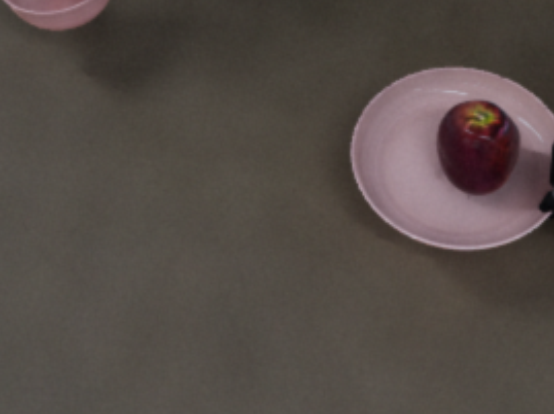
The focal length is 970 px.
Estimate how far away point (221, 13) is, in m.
1.104
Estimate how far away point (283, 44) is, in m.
1.071
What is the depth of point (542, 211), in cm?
84.5
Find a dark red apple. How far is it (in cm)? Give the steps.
Pixel: (472, 151)
Edge pixels: (478, 99), (478, 195)
Size in pixels = 195 - 99 = 96 px
Real size ≈ 8.4 cm
Depth = focal length × real size / size in pixels = 970 × 8.4 / 96 = 84.9 cm
